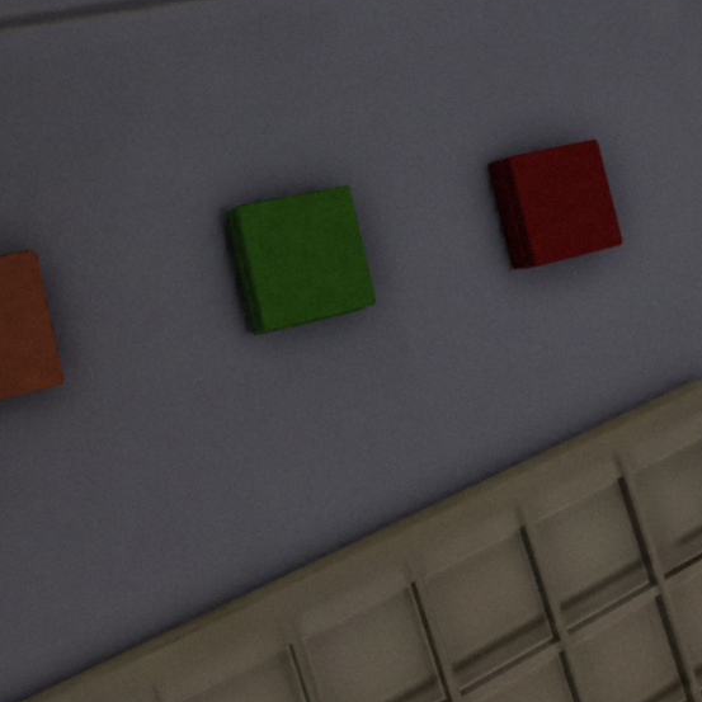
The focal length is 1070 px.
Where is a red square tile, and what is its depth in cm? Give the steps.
Pixel: (578, 203)
Edges: (549, 148), (576, 256)
Size in pixels = sqrt((576 - 549)^2 + (256 - 148)^2) = 111 px
True size ≈ 2.5 cm
Depth = focal length * true size / size in pixels = 1070 * 2.5 / 111 = 24.1 cm
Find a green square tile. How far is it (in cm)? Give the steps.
Pixel: (314, 282)
Edges: (290, 195), (318, 318)
Size in pixels = sqrt((318 - 290)^2 + (318 - 195)^2) = 126 px
True size ≈ 2.6 cm
Depth = focal length * true size / size in pixels = 1070 * 2.6 / 126 = 22.1 cm
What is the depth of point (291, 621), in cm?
20.8
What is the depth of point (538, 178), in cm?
24.4
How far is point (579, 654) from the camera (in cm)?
23.7
